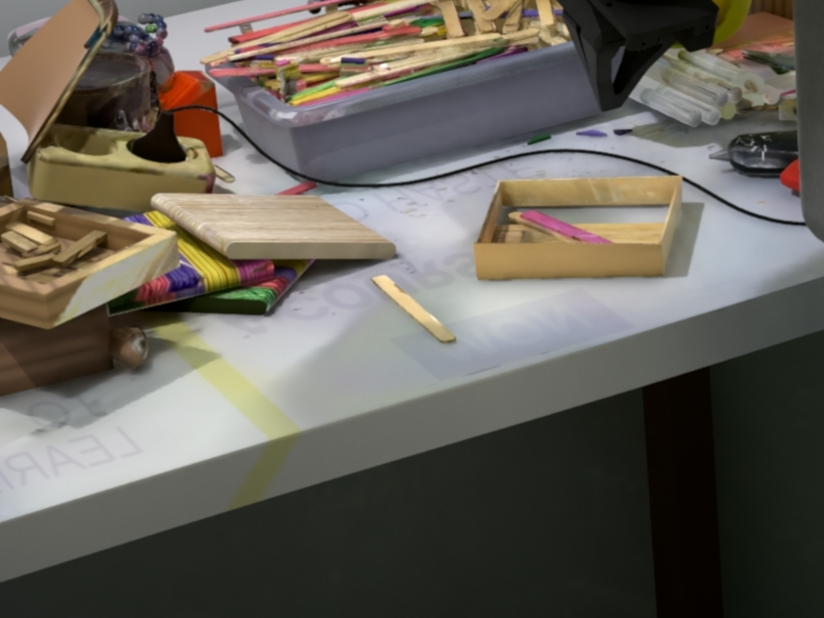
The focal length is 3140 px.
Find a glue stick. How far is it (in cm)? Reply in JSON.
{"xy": [689, 89], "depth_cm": 197.6}
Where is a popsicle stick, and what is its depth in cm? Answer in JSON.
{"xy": [345, 14], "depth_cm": 197.4}
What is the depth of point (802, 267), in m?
1.74
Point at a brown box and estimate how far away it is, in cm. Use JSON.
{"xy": [71, 259], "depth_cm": 167.0}
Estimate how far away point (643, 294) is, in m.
1.72
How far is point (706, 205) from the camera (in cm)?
183.6
